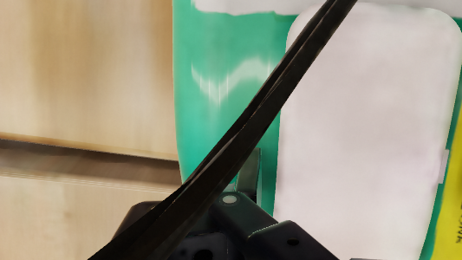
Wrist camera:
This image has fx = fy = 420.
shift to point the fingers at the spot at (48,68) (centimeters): left: 13, then up: 3
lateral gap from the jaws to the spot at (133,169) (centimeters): left: 11
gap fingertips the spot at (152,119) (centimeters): 10
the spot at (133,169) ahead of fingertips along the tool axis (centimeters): 4
